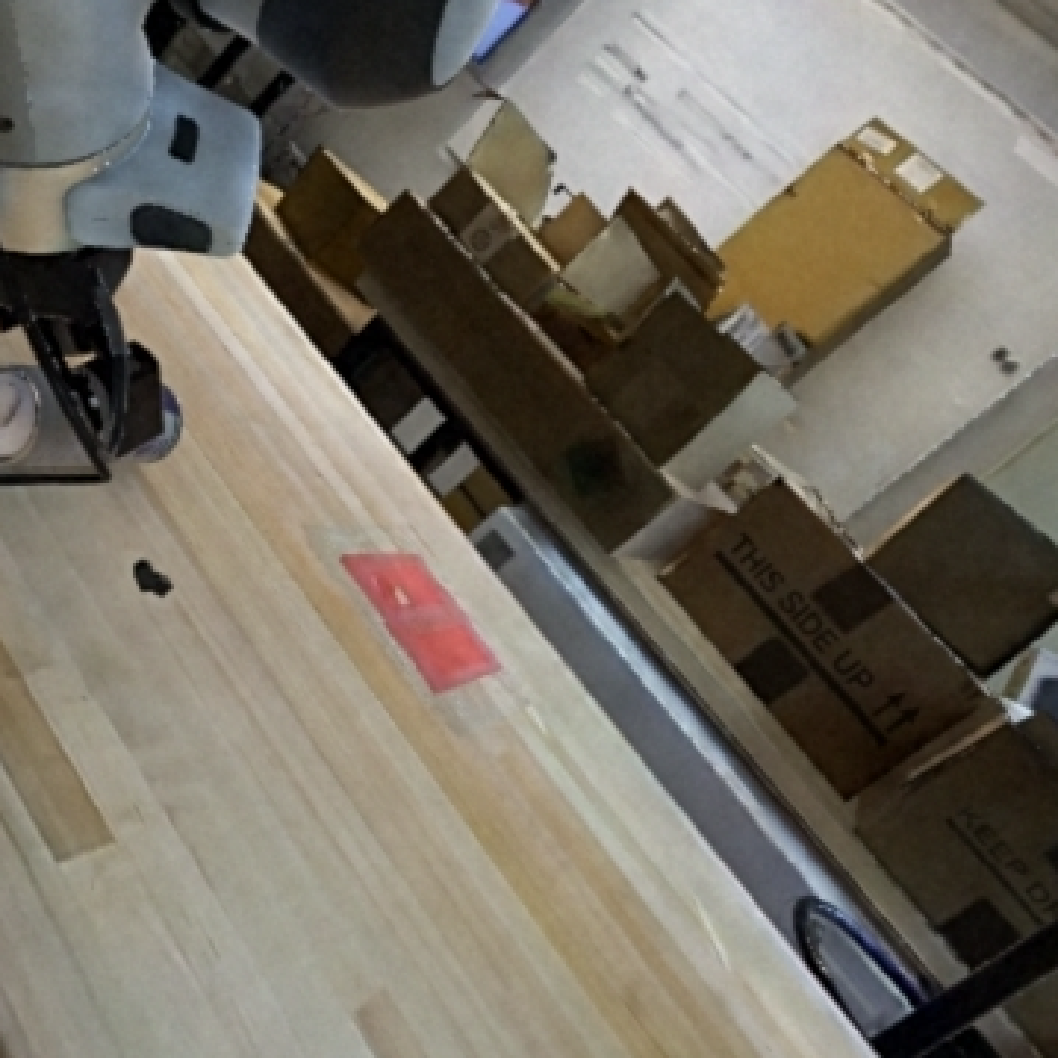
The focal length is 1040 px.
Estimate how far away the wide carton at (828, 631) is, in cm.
153.8
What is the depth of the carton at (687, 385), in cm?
145.9
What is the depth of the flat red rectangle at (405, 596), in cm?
83.0
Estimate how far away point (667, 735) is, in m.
1.463
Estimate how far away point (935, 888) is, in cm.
137.5
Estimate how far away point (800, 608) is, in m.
1.582
